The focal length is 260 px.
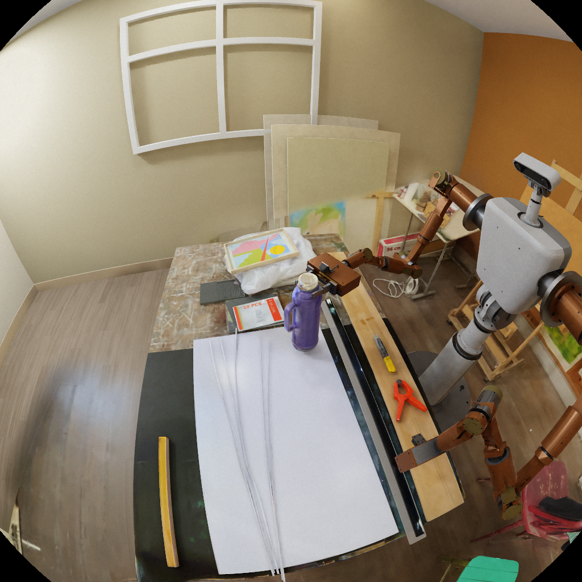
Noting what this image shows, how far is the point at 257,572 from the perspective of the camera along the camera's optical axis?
38.8cm

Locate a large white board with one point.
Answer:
(319,486)

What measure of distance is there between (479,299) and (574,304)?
44.9 centimetres

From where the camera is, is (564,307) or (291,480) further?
(291,480)

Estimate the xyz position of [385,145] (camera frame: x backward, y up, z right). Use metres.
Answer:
(-1.929, 1.272, 0.824)

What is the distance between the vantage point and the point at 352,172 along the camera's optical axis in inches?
79.96

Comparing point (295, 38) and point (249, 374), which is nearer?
point (249, 374)

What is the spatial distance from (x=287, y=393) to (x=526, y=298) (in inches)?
31.70

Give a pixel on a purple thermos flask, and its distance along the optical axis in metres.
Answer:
(302, 315), 0.779 metres

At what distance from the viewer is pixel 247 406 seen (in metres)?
0.775

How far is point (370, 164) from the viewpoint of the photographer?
201.3 cm

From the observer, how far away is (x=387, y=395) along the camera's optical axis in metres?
0.802

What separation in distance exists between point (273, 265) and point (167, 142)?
1444mm

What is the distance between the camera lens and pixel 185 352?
0.920 meters

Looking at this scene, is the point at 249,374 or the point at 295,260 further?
the point at 295,260

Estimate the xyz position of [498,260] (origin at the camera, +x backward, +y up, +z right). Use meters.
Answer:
(-0.612, 0.094, 0.631)

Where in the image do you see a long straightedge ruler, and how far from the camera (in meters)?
(371,419), 0.740 meters

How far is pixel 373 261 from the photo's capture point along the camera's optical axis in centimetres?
93.2

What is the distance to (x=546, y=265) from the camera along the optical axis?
1.394ft

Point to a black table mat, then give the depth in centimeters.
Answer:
(174, 366), 87.0 centimeters

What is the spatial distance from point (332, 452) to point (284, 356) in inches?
15.17
